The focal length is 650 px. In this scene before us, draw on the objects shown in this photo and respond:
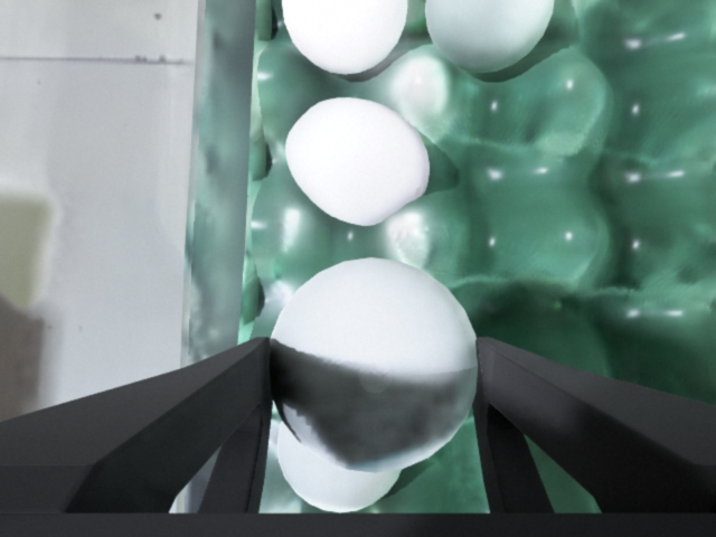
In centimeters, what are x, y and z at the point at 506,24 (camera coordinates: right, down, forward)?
(4.6, -7.6, 20.2)

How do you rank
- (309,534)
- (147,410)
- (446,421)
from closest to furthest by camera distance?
(309,534)
(147,410)
(446,421)

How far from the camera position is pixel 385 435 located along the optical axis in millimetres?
110

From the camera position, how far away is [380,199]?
212mm

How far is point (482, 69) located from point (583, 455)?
7.03 inches

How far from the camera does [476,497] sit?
233mm

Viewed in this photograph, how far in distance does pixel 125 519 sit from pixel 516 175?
218 mm

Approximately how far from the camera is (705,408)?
0.221 ft

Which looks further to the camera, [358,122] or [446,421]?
[358,122]

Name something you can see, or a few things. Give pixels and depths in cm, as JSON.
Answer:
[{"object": "egg", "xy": [359, 368], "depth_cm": 10.7}]

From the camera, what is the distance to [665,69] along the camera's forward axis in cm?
23.3

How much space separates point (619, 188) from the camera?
0.25m

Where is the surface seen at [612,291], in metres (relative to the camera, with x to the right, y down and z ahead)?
(0.095, 0.009, 0.243)

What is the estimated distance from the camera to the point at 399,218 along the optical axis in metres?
0.21

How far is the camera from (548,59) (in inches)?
8.84

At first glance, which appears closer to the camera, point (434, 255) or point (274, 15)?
point (434, 255)

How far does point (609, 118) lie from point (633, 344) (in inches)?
3.24

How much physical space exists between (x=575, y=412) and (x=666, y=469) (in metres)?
0.02
